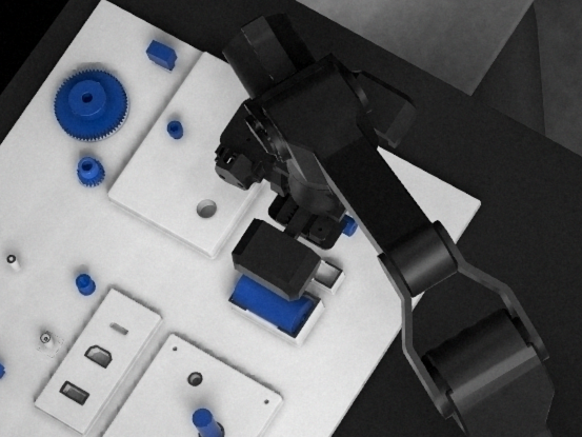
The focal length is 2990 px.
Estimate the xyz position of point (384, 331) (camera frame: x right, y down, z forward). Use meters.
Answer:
(0.076, 0.091, 2.415)

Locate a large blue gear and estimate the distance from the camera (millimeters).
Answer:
(88,114), 2507 millimeters

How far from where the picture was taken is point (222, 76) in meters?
2.507

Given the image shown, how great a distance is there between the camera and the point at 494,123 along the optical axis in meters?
2.475

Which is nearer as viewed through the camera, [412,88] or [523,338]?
[523,338]

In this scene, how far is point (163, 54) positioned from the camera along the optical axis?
2.510 metres

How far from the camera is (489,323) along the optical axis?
202.6cm

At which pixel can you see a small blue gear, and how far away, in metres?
(87, 173), 2.486 metres

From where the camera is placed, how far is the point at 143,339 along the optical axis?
95.95 inches

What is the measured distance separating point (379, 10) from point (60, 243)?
1.428 feet

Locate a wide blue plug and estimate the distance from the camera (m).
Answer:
[161,51], 2.511 m

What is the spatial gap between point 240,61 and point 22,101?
357 millimetres

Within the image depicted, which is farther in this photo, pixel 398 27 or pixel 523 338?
pixel 398 27

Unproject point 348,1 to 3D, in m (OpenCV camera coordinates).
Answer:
(0.053, -0.200, 2.761)

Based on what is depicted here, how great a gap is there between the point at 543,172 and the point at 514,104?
0.501 meters

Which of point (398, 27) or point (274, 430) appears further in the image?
point (398, 27)

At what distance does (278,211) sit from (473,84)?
1.358 feet

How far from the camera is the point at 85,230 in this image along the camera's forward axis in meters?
2.490

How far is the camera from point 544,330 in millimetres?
2401

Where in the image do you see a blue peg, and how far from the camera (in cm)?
[204,418], 235.9 cm

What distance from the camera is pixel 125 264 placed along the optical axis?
97.37 inches
